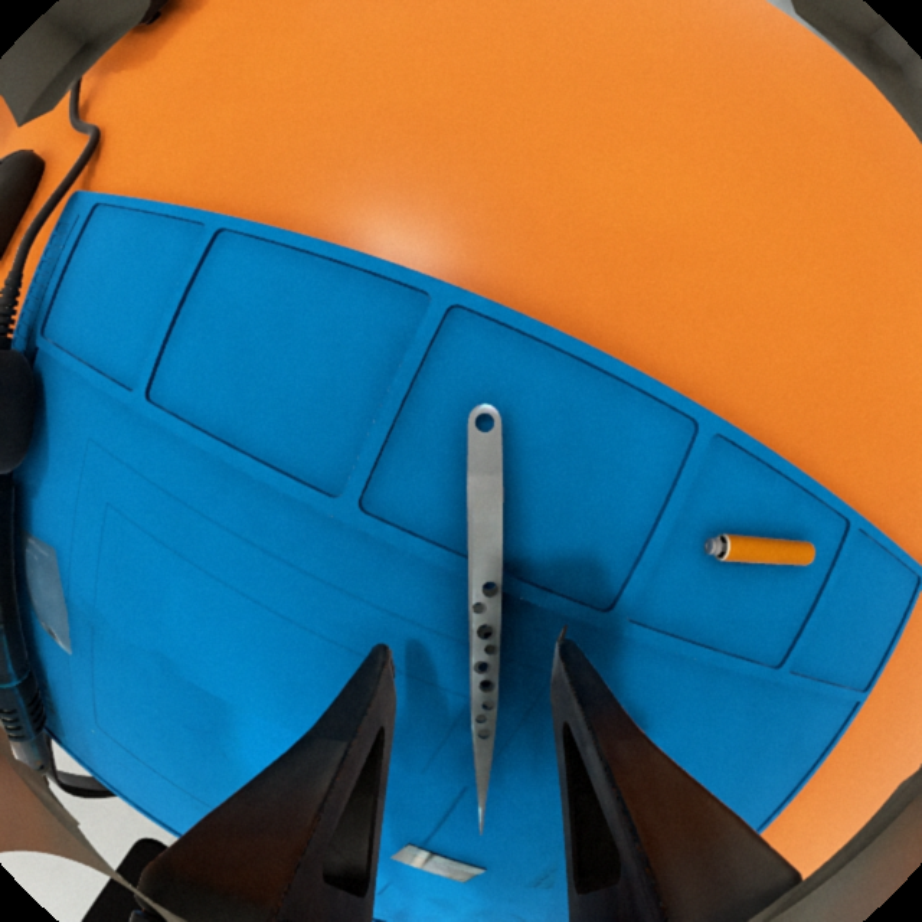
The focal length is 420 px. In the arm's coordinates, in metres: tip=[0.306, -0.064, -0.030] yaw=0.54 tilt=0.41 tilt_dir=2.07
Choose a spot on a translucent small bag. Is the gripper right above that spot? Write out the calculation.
Translucent small bag: pixel (48, 576)
Going straight down, the gripper lands at: (473, 642)
Gap right in the picture ≈ -0.184 m
Gap up in the picture ≈ -0.004 m
Picture right, in the arm's axes = (cos(yaw), sin(yaw)) = (cos(0.54), sin(0.54)) = (0.858, 0.514)
Picture up, in the arm's axes = (-sin(yaw), cos(yaw)) = (-0.514, 0.858)
Move = gap right * picture right + gap up * picture up = -0.184 * (0.858, 0.514) + (-0.004) * (-0.514, 0.858) = (-0.156, -0.098) m
Target = tip + move = (0.306, -0.064) + (-0.156, -0.098) = (0.150, -0.162) m
Distance to move = sqrt((-0.156)^2 + (-0.098)^2) = 0.184 m
Lined up (within 0.02 m)? 0.184 >= 0.02, so no
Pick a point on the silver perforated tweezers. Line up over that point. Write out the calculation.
Silver perforated tweezers: pixel (481, 455)
Going straight down, the gripper lands at: (473, 642)
Gap right in the picture ≈ 0.002 m
Gap up in the picture ≈ 0.049 m
Picture right, in the arm's axes = (cos(yaw), sin(yaw)) = (cos(0.54), sin(0.54)) = (0.858, 0.514)
Picture up, in the arm's axes = (-sin(yaw), cos(yaw)) = (-0.514, 0.858)
Move = gap right * picture right + gap up * picture up = 0.002 * (0.858, 0.514) + 0.049 * (-0.514, 0.858) = (-0.023, 0.043) m
Target = tip + move = (0.306, -0.064) + (-0.023, 0.043) = (0.283, -0.021) m
Distance to move = sqrt((-0.023)^2 + 0.043^2) = 0.049 m
Lined up before the move (within 0.02 m)? 0.049 >= 0.02, so no
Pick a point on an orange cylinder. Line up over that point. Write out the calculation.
Orange cylinder: pixel (746, 553)
Going straight down, the gripper lands at: (473, 642)
Gap right in the picture ≈ 0.083 m
Gap up in the picture ≈ 0.019 m
Picture right, in the arm's axes = (cos(yaw), sin(yaw)) = (cos(0.54), sin(0.54)) = (0.858, 0.514)
Picture up, in the arm's axes = (-sin(yaw), cos(yaw)) = (-0.514, 0.858)
Move = gap right * picture right + gap up * picture up = 0.083 * (0.858, 0.514) + 0.019 * (-0.514, 0.858) = (0.061, 0.059) m
Target = tip + move = (0.306, -0.064) + (0.061, 0.059) = (0.367, -0.005) m
Distance to move = sqrt(0.061^2 + 0.059^2) = 0.085 m
Lined up before the move (within 0.02 m)? 0.085 >= 0.02, so no
